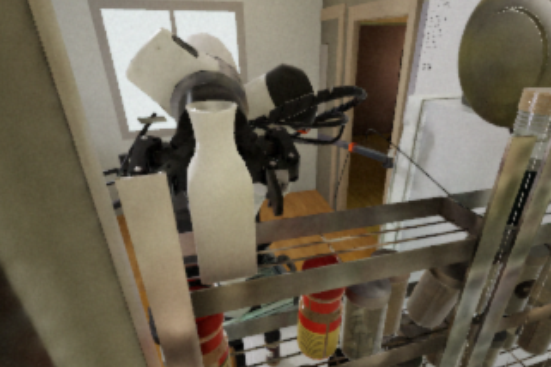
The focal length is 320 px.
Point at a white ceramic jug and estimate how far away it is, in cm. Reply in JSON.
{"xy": [222, 203], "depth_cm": 22.4}
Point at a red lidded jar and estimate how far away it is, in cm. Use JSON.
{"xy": [311, 342], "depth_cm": 32.0}
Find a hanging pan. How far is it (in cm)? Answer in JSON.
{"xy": [500, 28], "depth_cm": 50.3}
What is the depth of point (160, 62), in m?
0.32
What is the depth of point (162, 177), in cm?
17.5
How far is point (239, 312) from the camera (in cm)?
120.3
